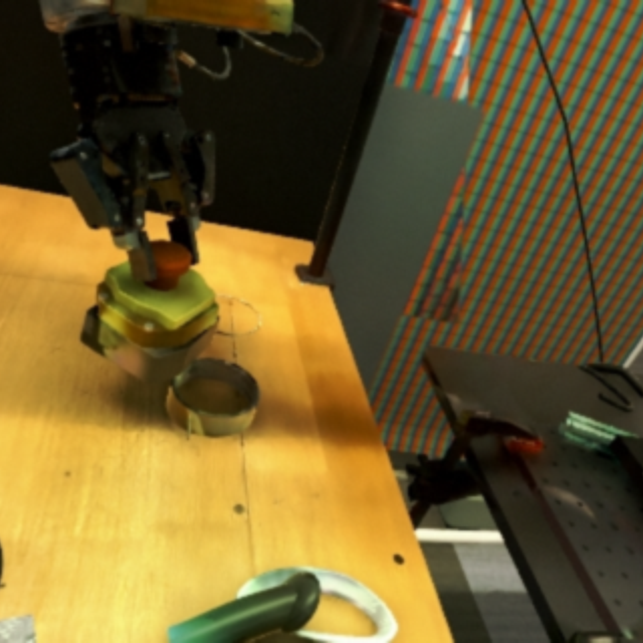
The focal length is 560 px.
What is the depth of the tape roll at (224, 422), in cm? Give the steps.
True size ≈ 8.6 cm
Edge pixels: (167, 398), (259, 398)
Apparent size = 259 - 167 = 92 px
Distance = focal length × true size / apparent size = 560 × 8.6 / 92 = 52.3 cm
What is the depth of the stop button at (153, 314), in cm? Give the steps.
True size ≈ 10.5 cm
Edge pixels: (122, 367), (190, 255)
Apparent size = √((190 - 122)² + (367 - 255)²) = 131 px
Distance = focal length × true size / apparent size = 560 × 10.5 / 131 = 44.9 cm
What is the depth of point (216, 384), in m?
0.557
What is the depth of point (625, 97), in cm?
110.9
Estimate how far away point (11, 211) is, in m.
0.729
